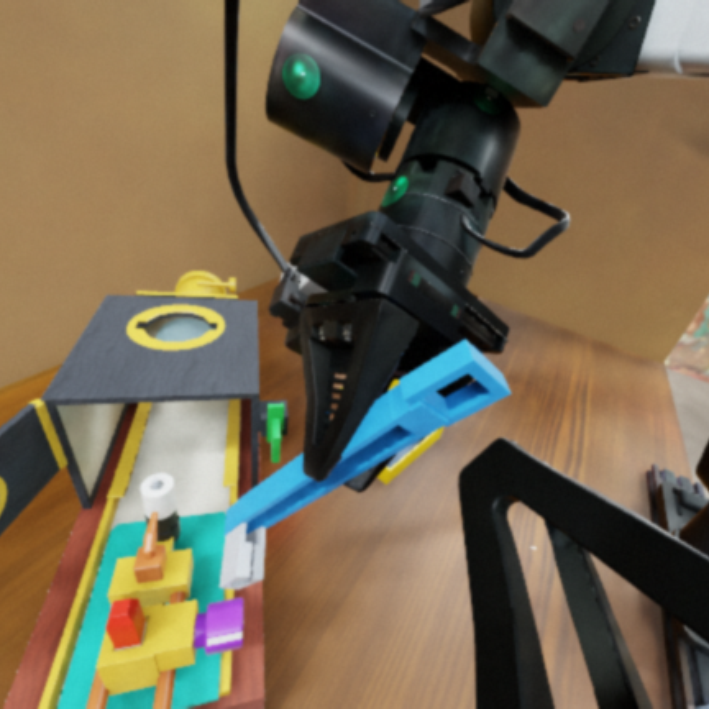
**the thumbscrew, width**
The span of the thumbscrew from edge to edge is 27 mm.

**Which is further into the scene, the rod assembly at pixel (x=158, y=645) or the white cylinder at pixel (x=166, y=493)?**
Comparing how far the rod assembly at pixel (x=158, y=645) and the white cylinder at pixel (x=166, y=493) are from the camera, the farther is the white cylinder.

